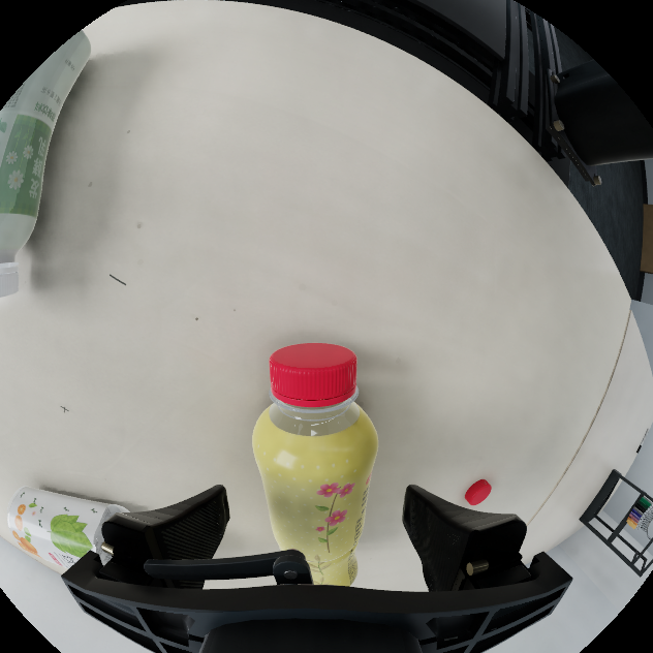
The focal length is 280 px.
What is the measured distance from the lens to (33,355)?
11.1 cm

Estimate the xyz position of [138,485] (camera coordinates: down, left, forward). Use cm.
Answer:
(11.6, 14.1, 14.7)

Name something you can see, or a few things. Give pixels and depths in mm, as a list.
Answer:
- yellow bottle (294, 440): 105 mm

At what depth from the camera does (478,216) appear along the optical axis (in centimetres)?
15.9

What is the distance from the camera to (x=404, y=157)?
14.1cm

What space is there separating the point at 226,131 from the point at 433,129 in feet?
0.41

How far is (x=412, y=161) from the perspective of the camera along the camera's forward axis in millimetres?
142

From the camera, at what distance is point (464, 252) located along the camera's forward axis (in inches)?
6.37

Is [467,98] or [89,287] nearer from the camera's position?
[89,287]

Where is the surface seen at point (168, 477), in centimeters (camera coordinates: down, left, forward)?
(10.5, 11.2, 15.1)

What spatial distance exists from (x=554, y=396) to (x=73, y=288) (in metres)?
0.43

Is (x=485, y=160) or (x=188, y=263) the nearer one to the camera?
(x=188, y=263)

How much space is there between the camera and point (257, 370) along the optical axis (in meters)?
0.15

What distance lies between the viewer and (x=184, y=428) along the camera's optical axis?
14.7 centimetres

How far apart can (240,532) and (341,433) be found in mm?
162

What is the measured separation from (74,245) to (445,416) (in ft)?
0.91

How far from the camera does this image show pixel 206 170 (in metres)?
0.12
